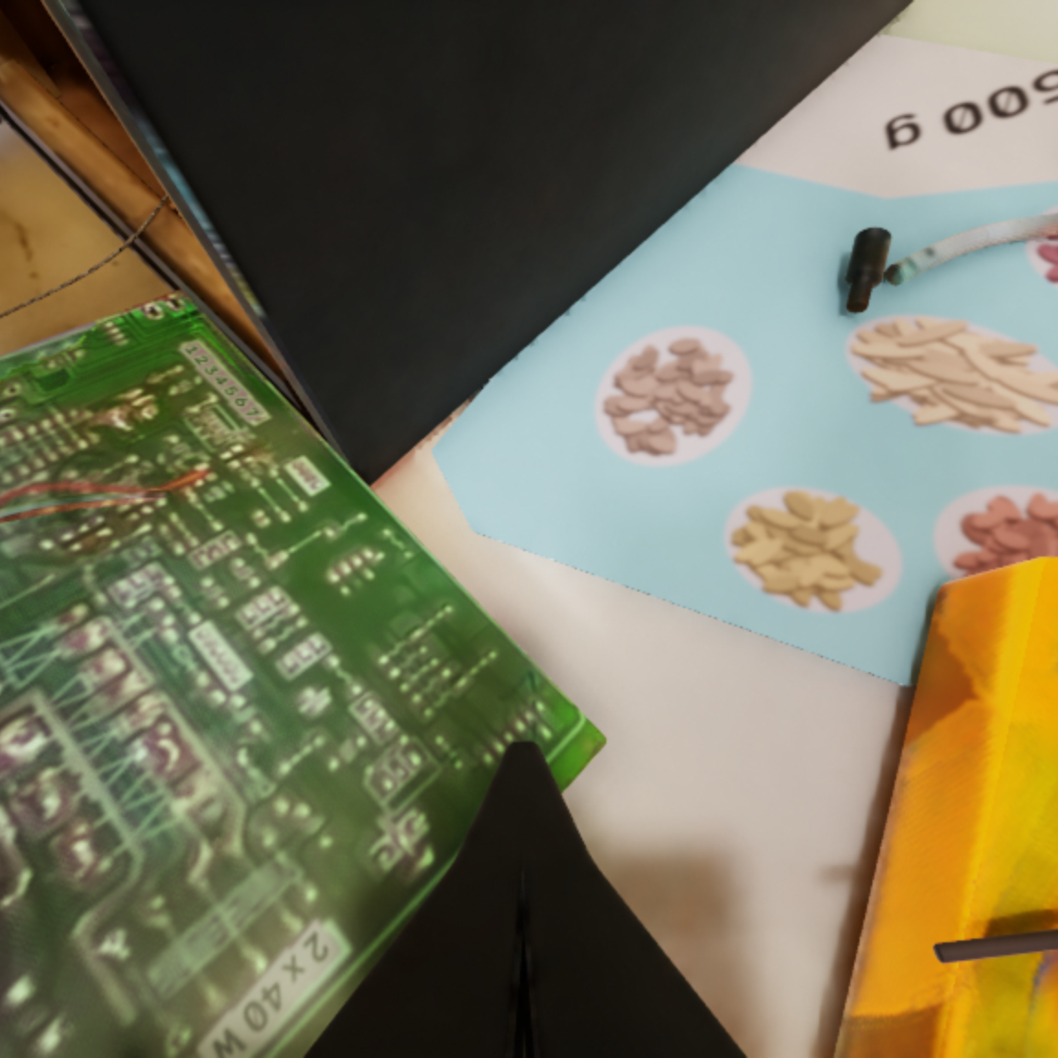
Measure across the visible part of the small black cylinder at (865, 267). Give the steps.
Physical size ~ 2.3 cm
Opposite edges: (854, 314), (876, 228)
Size in pixels = sqrt((876 - 854)**2 + (314 - 228)**2) = 89 px
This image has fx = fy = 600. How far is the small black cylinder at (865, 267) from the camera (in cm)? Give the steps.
Depth = focal length * physical size / size in pixels = 600 * 2.3 / 89 = 15.5 cm
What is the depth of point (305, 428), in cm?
14.1
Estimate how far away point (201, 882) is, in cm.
9.4
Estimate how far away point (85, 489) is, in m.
0.123
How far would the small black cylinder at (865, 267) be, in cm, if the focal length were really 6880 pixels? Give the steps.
Depth = focal length * physical size / size in pixels = 6880 * 2.3 / 89 = 177.8 cm
